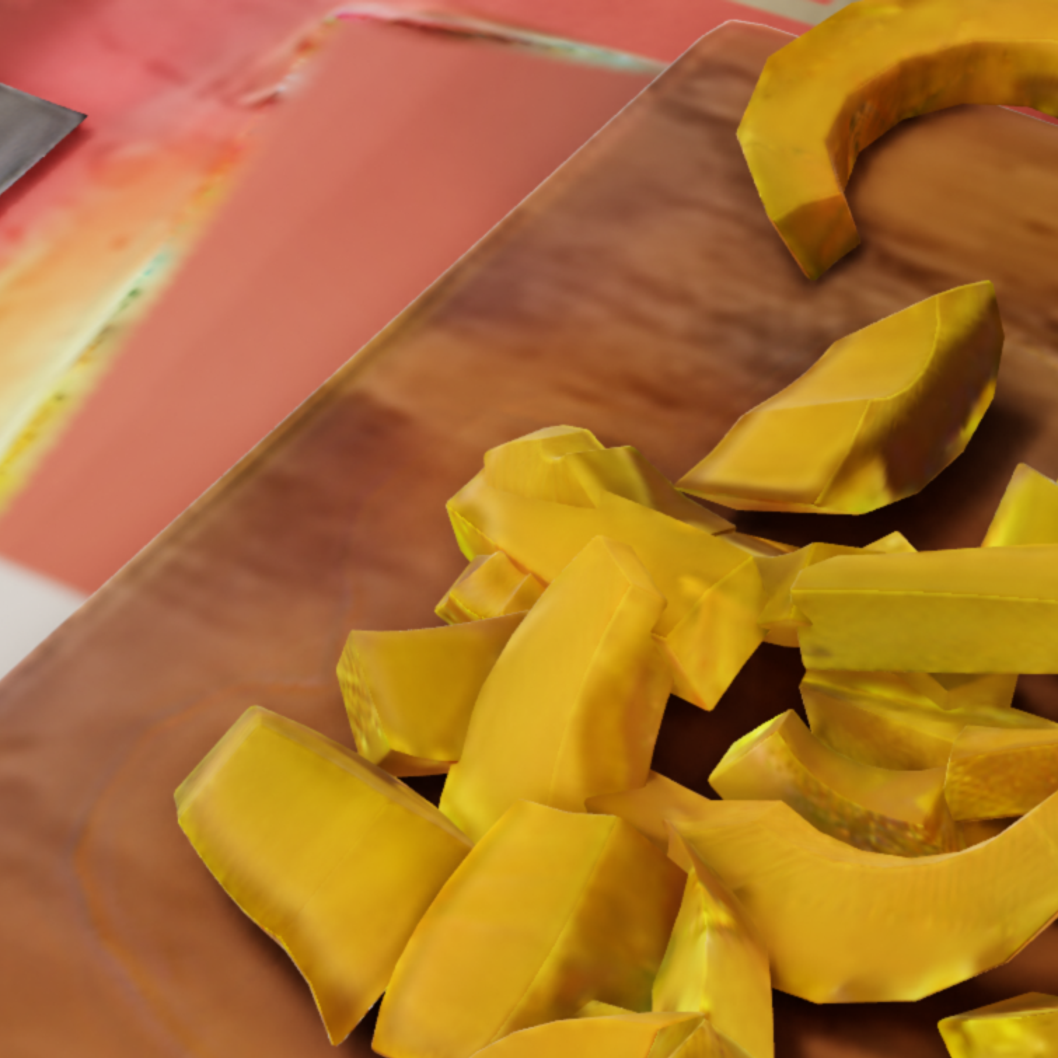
Please tell me how long the pumpkin chunk @ [887, 391] is.
A. 2.1 inches B. 3.3 inches
Answer:
A.
